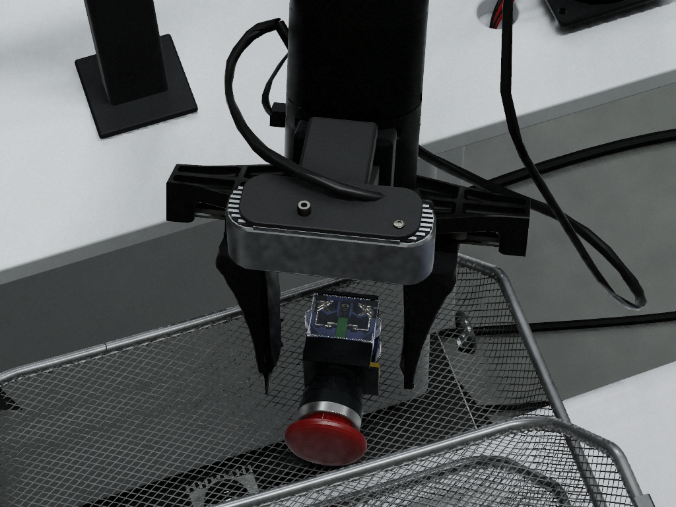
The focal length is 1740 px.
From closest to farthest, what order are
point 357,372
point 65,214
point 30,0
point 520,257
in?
point 357,372, point 65,214, point 30,0, point 520,257

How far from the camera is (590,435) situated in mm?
709

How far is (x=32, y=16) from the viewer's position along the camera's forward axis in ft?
3.482

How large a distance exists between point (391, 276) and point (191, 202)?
0.398 ft

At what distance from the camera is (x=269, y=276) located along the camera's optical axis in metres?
0.752

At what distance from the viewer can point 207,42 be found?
3.437 ft

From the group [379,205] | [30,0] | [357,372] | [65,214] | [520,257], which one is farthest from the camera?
[520,257]

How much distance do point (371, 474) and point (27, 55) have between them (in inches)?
17.00

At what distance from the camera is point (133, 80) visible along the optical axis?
3.295 feet

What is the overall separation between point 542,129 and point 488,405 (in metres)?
0.353

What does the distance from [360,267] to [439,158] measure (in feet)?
0.399

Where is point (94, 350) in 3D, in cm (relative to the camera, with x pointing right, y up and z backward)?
(-11.5, -4.6, -82.1)

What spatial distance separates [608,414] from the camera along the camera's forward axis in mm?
909

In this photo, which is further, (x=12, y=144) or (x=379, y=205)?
(x=12, y=144)

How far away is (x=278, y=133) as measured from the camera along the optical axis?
1011mm

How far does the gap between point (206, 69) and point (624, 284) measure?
883mm

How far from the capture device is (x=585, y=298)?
181.4cm

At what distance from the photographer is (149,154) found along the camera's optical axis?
1006mm

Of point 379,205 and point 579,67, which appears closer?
point 379,205

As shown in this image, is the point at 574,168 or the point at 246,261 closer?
the point at 246,261

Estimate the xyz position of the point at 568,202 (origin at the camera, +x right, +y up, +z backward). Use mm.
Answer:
(249, 55, -1878)

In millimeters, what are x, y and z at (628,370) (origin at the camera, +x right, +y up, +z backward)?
(295, -119, -1769)

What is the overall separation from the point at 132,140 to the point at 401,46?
348 mm
